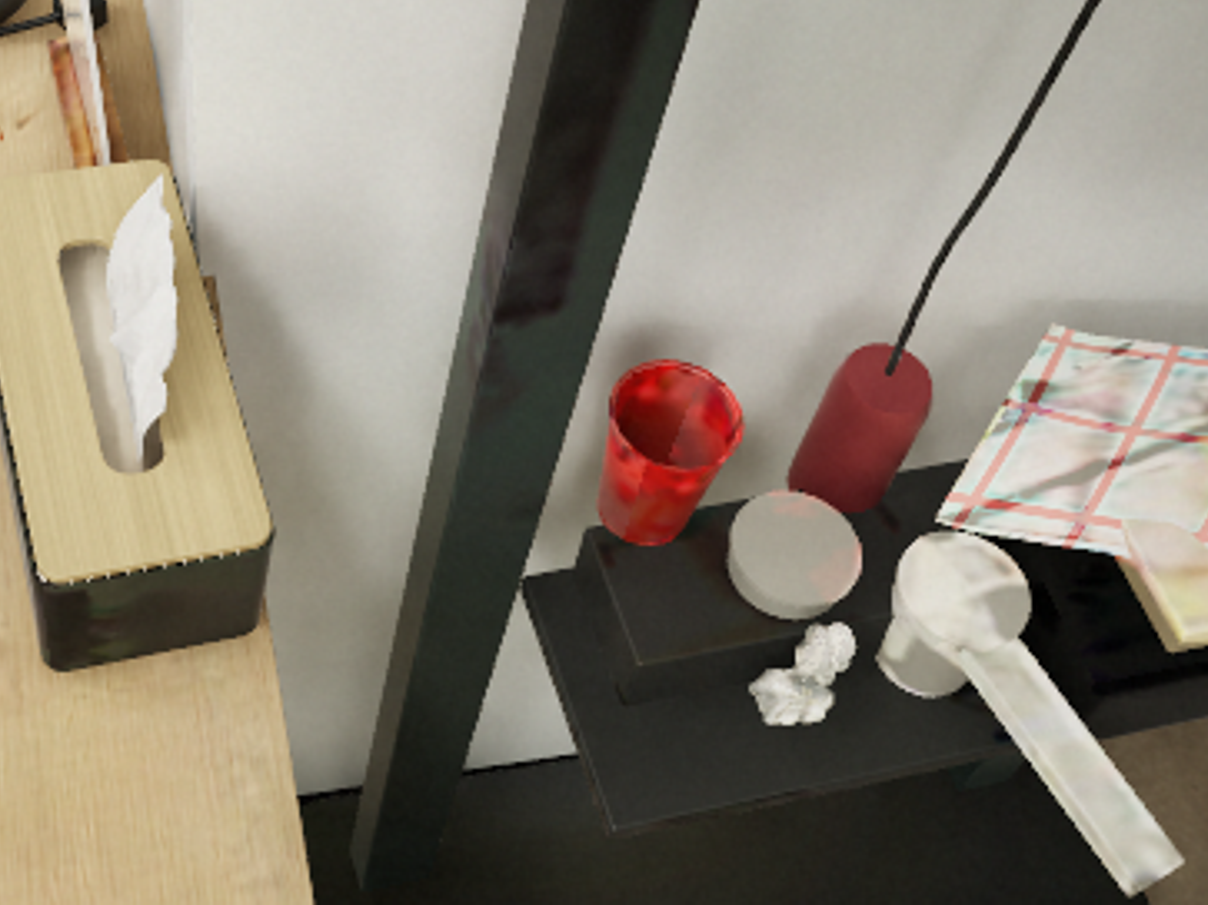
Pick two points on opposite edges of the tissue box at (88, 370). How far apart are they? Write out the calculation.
Physical span ≈ 10.0 cm
Endpoints: (0, 388), (219, 344)
Span in the image = √((219 − 0)² + (388 − 344)²) = 223 px
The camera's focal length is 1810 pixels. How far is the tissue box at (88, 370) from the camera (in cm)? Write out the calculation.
Distance = focal length × physical span ÷ span in the image = 1810 × 10.0 ÷ 223 = 81.2 cm
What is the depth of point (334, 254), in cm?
96.5
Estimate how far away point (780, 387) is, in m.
1.155
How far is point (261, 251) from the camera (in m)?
0.951
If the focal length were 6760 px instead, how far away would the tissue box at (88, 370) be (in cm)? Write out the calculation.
Distance = focal length × physical span ÷ span in the image = 6760 × 10.0 ÷ 223 = 303.1 cm
